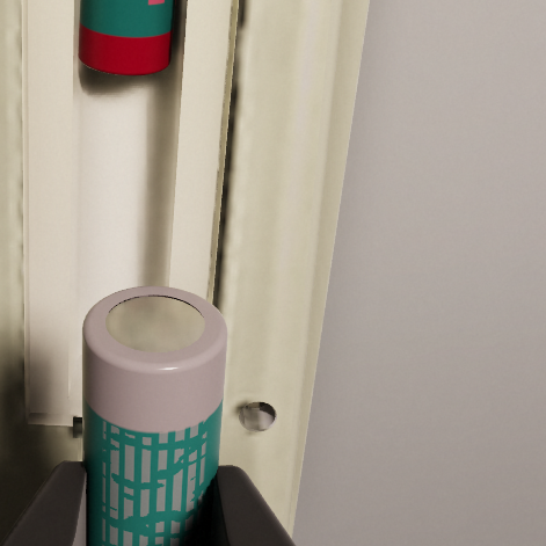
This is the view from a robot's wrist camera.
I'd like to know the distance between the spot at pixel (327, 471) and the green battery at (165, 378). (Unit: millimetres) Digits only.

141

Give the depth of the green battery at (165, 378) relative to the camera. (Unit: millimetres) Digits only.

90

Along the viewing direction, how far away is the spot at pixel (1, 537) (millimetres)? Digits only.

179

